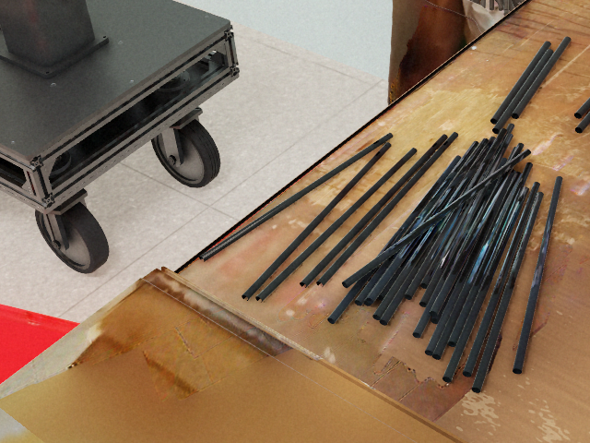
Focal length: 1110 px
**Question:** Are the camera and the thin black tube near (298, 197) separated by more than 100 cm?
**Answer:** yep

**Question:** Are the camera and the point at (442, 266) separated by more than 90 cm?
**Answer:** yep

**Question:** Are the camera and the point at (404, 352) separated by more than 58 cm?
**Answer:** yep

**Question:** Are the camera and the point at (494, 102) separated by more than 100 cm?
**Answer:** yep

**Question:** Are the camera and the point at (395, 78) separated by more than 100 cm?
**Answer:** yep

